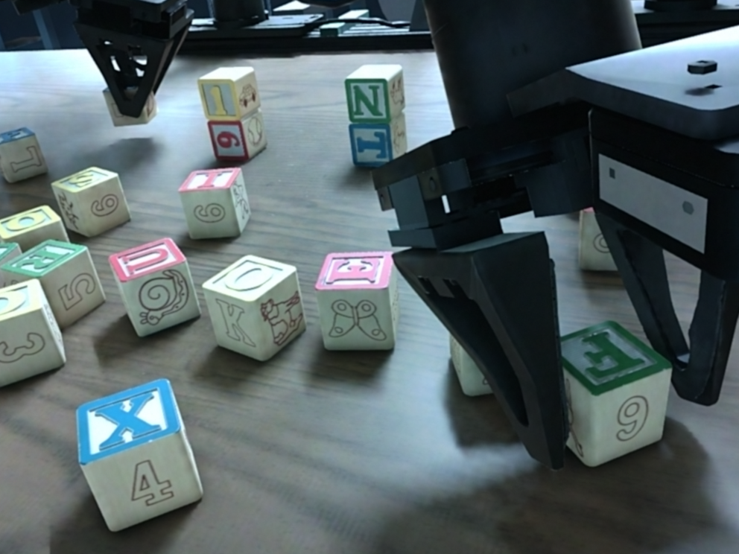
* **the letter block located at (x=355, y=312) depth from viewpoint:** 27.0 centimetres
* **point (x=272, y=348) observed depth:** 28.2 centimetres
* **point (x=451, y=5) / the letter block located at (x=355, y=312) distance:** 12.6 centimetres
* **point (x=351, y=421) depth from viewpoint:** 24.4 centimetres
* **dist point (x=494, y=221) to point (x=381, y=21):** 64.6 centimetres
* **farthest of point (x=587, y=108) and point (x=381, y=21):** point (x=381, y=21)
* **camera-to-point (x=307, y=310) distance:** 31.2 centimetres
